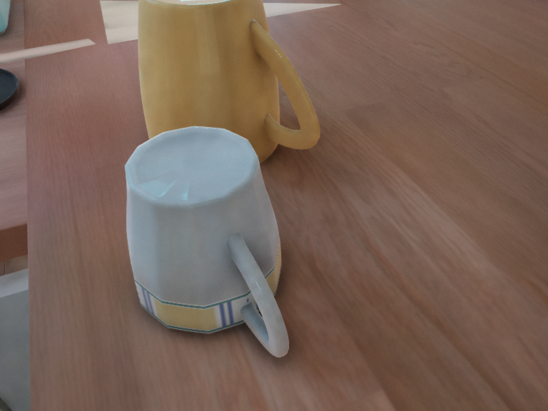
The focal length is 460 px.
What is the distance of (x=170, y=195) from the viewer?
194 mm

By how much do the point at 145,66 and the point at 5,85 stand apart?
215 mm

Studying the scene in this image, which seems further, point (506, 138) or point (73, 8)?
point (73, 8)

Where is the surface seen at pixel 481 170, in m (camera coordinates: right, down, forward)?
(0.151, -0.026, 0.332)

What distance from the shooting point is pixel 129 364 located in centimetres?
22.1

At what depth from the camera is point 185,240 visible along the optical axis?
198mm

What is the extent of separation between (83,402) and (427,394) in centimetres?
15.7

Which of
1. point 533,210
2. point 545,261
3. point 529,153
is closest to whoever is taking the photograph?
point 545,261

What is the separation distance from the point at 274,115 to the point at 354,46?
0.21 meters

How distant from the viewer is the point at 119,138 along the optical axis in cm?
36.7

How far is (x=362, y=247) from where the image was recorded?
27.7 centimetres

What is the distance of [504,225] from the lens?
0.952 feet

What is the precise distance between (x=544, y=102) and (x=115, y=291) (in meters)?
0.39

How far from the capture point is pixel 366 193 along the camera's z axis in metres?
0.31

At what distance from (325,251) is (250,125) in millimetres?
102

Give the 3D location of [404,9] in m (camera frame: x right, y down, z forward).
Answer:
(0.165, -0.248, 0.578)

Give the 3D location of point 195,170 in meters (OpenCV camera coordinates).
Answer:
(-0.036, -0.016, 0.207)

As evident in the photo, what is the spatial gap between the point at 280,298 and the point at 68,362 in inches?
4.35

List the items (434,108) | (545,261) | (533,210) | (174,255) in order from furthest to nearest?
(434,108) > (533,210) > (545,261) > (174,255)

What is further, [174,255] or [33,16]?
[33,16]

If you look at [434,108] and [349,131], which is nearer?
[349,131]

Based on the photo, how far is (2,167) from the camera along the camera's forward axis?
0.34 meters

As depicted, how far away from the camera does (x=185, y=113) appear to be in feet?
0.97
